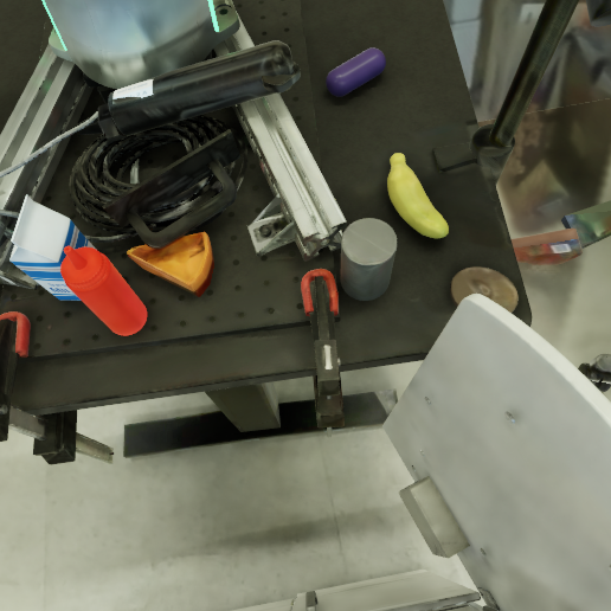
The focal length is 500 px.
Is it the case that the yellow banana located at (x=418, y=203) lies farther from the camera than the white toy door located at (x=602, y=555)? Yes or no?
Yes
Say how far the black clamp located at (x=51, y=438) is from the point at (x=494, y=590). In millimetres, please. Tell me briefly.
About 491 millimeters.
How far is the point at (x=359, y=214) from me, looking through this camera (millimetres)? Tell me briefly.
475 millimeters or so.
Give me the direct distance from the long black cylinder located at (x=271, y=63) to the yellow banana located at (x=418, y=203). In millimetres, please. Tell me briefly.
173 millimeters or so.
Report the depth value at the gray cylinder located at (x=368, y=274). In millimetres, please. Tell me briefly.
Roughly 392 millimeters from the viewpoint.
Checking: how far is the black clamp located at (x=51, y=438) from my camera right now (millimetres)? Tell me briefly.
Estimated at 444 millimeters.
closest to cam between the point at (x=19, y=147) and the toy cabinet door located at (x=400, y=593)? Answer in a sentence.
Pretty sure it's the point at (x=19, y=147).
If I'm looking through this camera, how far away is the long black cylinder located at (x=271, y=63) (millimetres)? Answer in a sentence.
It's 423 millimeters away.
